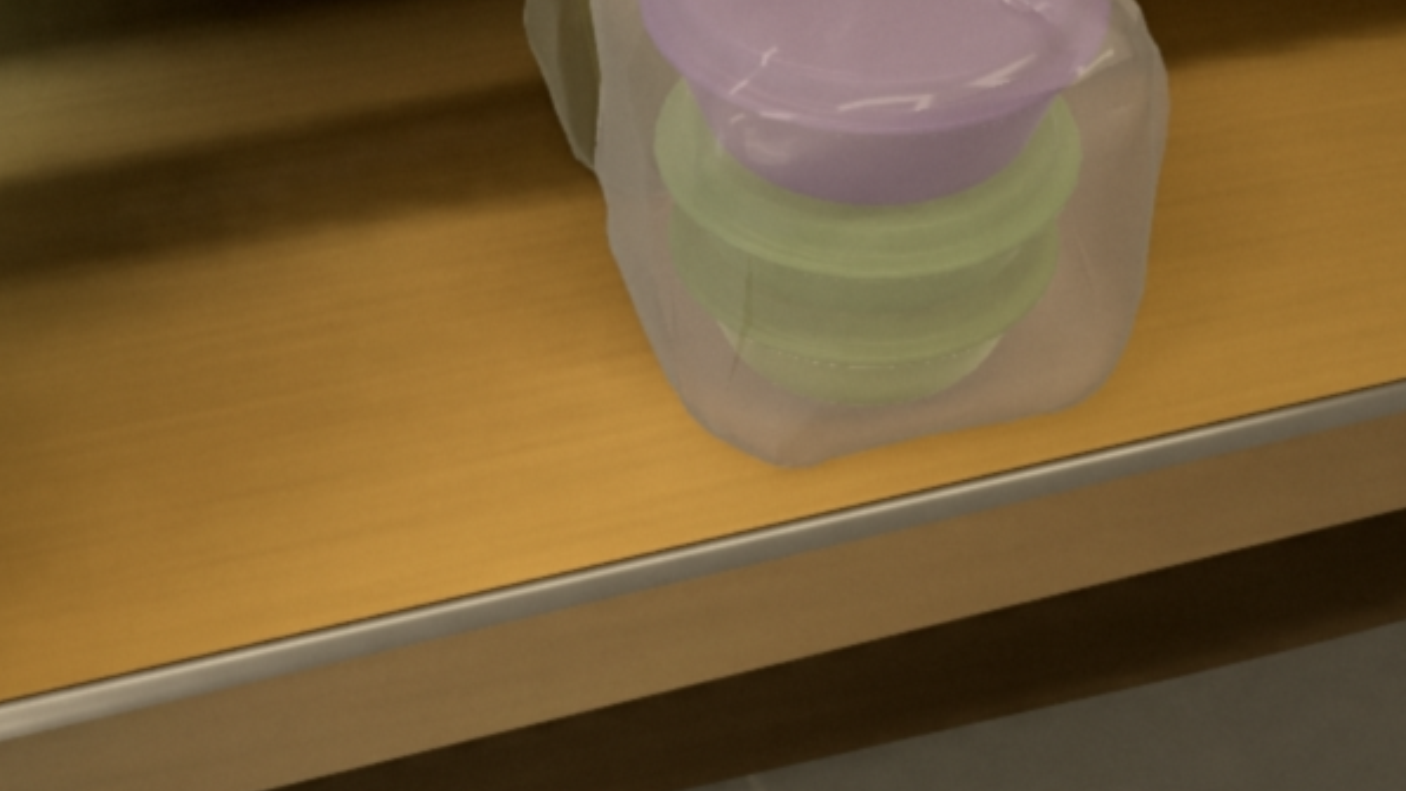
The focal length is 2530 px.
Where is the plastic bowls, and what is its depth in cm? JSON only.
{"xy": [897, 260], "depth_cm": 97.1}
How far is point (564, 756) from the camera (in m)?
1.10
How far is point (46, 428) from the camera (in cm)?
104.6
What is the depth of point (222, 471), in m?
1.03
